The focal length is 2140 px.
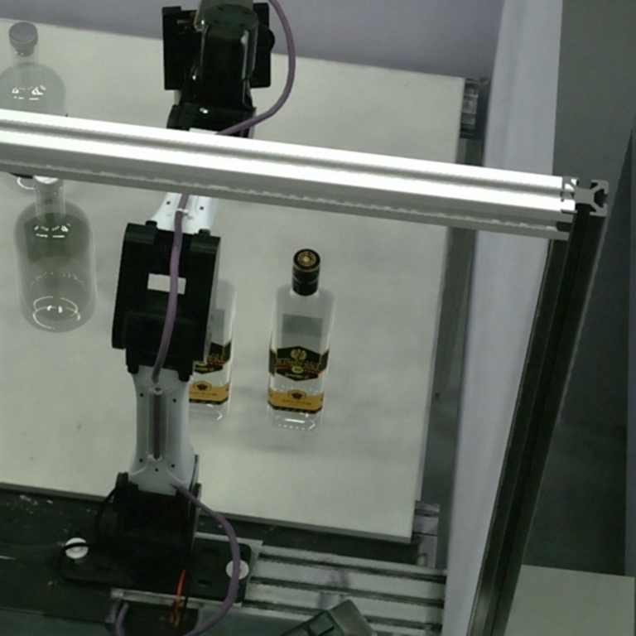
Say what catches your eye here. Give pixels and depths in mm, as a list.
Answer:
- clear flask bottle [59, 292]: 2454 mm
- clear square bottle [303, 362]: 2340 mm

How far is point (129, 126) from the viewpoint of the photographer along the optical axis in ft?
4.552

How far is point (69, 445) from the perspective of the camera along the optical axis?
2425 millimetres

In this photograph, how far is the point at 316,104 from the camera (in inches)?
108.51

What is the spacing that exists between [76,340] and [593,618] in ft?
2.234

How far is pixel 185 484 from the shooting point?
86.62 inches

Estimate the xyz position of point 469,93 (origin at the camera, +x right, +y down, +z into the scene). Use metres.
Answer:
(0.199, -0.294, 2.803)

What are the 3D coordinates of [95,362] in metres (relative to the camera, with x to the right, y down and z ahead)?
(-0.259, 0.052, 2.497)

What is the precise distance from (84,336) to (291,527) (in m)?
0.349

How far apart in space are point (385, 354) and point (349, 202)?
114.8cm

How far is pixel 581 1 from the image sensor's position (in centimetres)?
397.0

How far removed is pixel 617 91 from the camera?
12.590ft

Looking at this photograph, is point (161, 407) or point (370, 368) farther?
point (370, 368)

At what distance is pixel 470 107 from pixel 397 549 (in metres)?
0.678

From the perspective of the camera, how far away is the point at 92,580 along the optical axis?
230.7 centimetres

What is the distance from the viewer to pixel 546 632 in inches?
91.03

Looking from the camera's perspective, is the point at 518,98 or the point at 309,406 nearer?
the point at 518,98

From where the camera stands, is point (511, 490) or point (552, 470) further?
point (552, 470)
